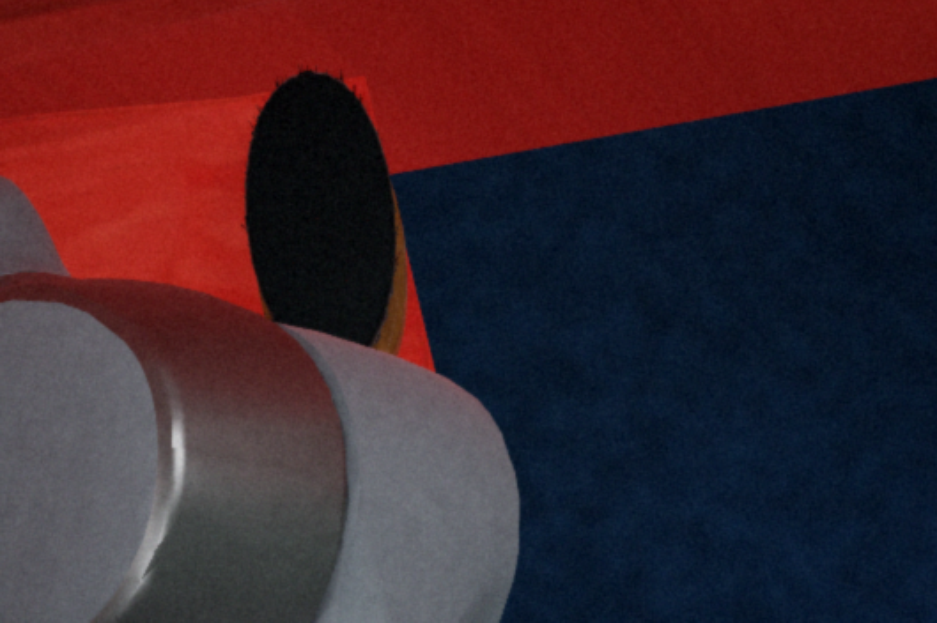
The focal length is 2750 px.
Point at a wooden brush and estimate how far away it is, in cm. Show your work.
Position in the image: (337, 227)
Edges: (248, 234), (396, 201)
Size in the image = √((396 − 248)² + (234 − 201)²) = 152 px
Actual size ≈ 6.6 cm
Depth = focal length × actual size ÷ size in the image = 2750 × 6.6 ÷ 152 = 119.4 cm
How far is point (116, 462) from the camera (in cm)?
58.4
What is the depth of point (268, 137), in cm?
120.1
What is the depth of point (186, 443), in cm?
57.8
